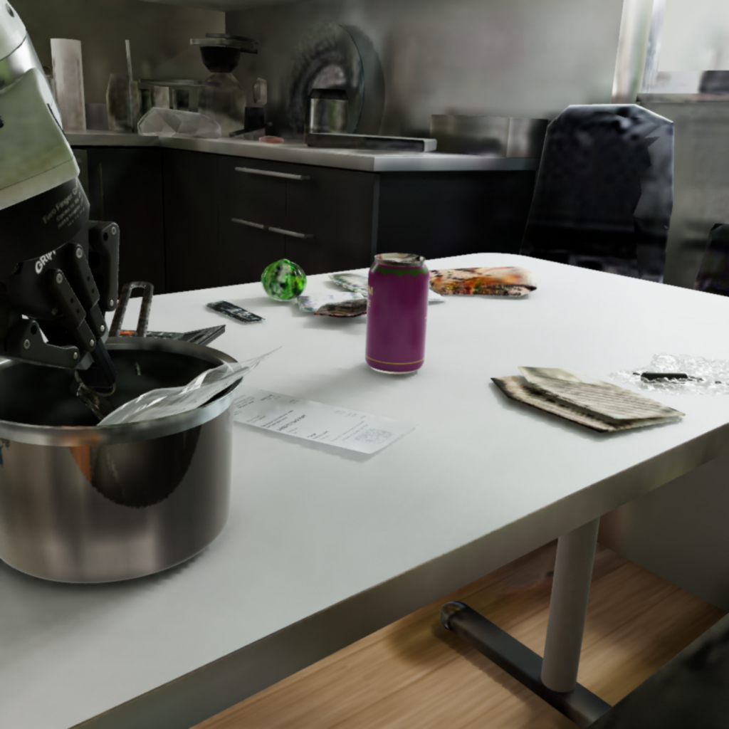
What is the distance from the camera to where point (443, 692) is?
4.793 feet

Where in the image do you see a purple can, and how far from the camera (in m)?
(388, 320), 0.842 m

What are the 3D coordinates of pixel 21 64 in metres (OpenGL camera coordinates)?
(-0.167, 0.146, -0.389)

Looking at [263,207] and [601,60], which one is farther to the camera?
[263,207]

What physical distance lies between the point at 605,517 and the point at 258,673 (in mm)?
1655

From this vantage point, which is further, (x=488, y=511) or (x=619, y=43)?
(x=619, y=43)

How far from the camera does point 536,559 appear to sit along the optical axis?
1.91 m

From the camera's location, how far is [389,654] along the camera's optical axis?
1556mm

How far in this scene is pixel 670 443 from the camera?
0.71 m

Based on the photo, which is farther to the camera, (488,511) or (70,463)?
(488,511)

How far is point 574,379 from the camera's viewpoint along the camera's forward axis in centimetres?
85.0

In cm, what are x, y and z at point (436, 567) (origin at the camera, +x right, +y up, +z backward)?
(4.7, -13.1, -51.7)

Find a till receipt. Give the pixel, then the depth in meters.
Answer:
[356, 431], 0.704 meters

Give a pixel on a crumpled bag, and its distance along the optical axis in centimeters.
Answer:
(507, 280), 127.2 centimeters

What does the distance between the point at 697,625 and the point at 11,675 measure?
63.28 inches

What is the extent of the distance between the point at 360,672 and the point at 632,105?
1411 mm

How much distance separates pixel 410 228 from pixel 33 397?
158.8 cm

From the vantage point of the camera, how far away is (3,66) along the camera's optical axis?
1.246 ft

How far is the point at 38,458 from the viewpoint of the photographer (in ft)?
1.43

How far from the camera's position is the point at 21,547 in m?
0.46
